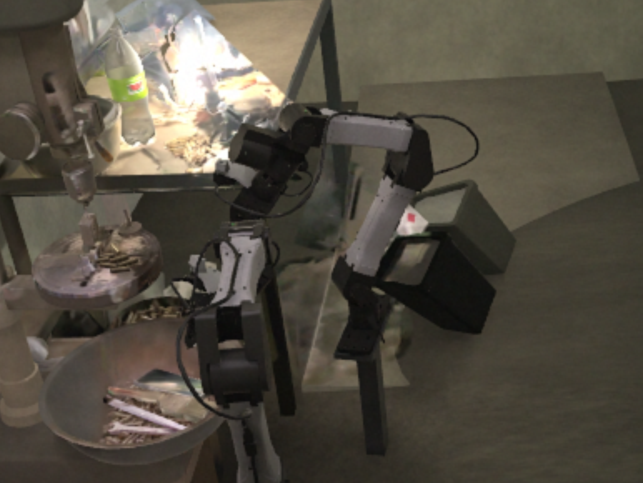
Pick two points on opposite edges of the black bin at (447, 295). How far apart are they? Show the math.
Physical span: about 18.8 cm
Edge pixels: (419, 314), (459, 248)
Span in pixels = sqrt((459 - 419)^2 + (314 - 248)^2) = 77 px
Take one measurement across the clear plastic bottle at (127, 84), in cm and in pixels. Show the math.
Physical span: about 26.4 cm
Edge pixels: (113, 28), (142, 143)
Span in pixels = sqrt((142 - 113)^2 + (143 - 28)^2) = 119 px
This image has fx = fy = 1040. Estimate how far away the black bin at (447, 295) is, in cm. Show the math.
Distance from the camera = focal length * physical span / span in pixels = 1040 * 18.8 / 77 = 253.9 cm
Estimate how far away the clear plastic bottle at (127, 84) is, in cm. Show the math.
Distance from the camera = focal length * physical span / span in pixels = 1040 * 26.4 / 119 = 230.7 cm
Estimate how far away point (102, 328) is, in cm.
271.5
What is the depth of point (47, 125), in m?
1.577
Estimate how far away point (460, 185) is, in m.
2.687
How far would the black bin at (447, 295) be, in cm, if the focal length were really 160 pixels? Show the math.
Distance from the camera = focal length * physical span / span in pixels = 160 * 18.8 / 77 = 39.1 cm
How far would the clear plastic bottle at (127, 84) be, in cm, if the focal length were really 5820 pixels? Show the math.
Distance from the camera = focal length * physical span / span in pixels = 5820 * 26.4 / 119 = 1291.2 cm
